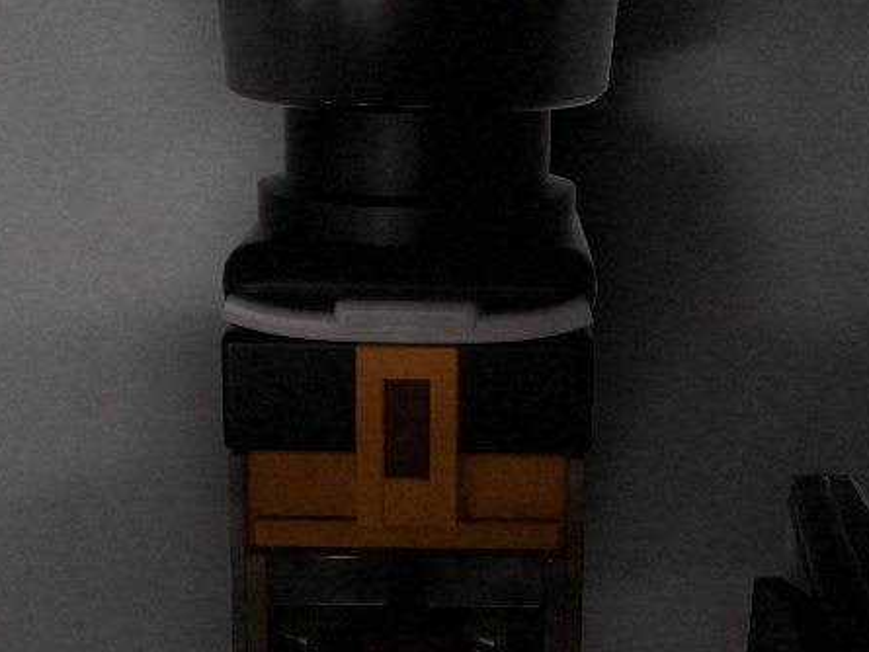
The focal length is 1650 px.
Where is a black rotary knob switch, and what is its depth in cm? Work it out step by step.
Pixel: (418, 508)
Endpoints: (226, 260), (593, 263)
Apparent span = √((593 − 226)² + (263 − 260)²) = 367 px
Physical span ≈ 2.7 cm
Depth = focal length × physical span ÷ apparent span = 1650 × 2.7 ÷ 367 = 12.1 cm
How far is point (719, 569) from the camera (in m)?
0.16
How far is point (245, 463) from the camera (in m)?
0.12
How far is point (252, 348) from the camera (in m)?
0.12
